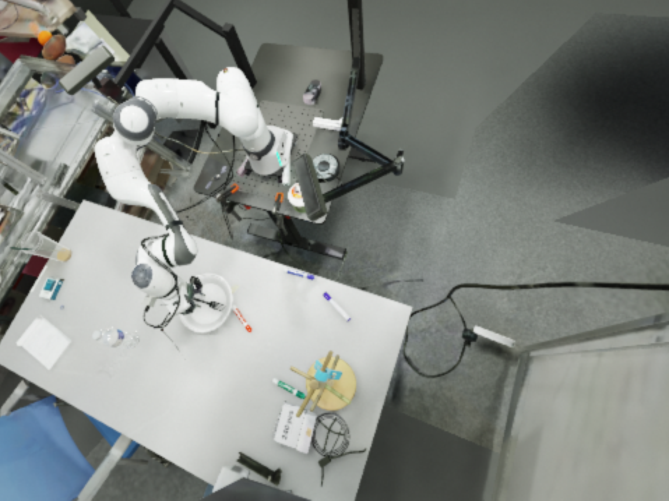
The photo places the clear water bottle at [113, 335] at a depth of 1.2 meters.
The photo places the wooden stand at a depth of 1.1 meters.
